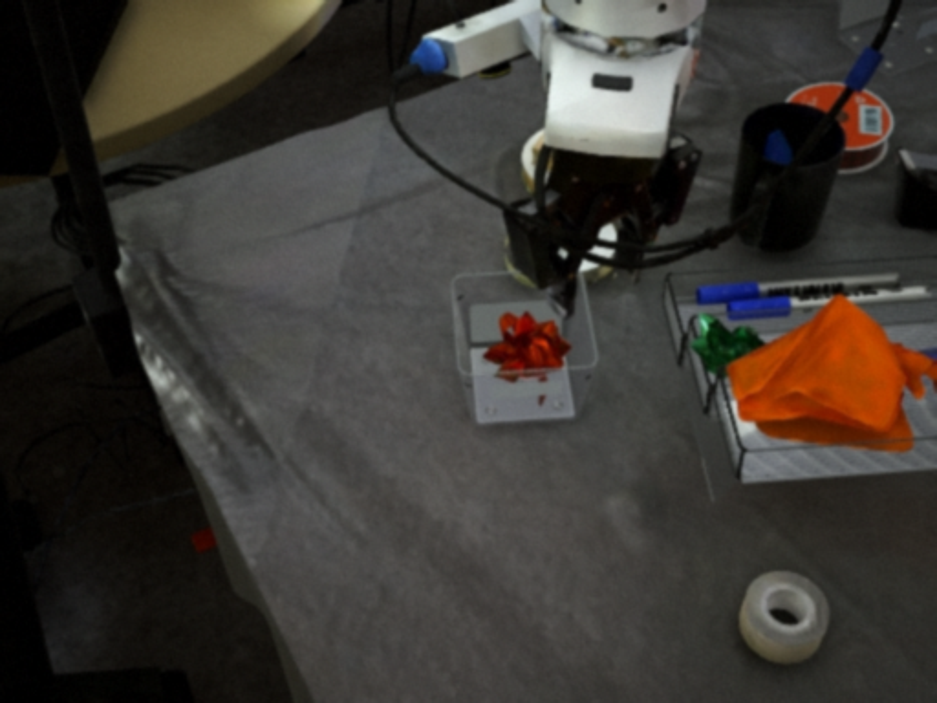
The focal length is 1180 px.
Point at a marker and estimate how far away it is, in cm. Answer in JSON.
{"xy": [811, 286], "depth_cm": 95.0}
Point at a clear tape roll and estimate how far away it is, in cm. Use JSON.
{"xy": [789, 595], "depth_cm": 77.1}
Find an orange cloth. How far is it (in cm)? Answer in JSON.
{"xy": [859, 401], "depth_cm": 72.3}
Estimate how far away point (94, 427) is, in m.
1.811
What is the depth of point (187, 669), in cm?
154.5
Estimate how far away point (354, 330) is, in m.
0.957
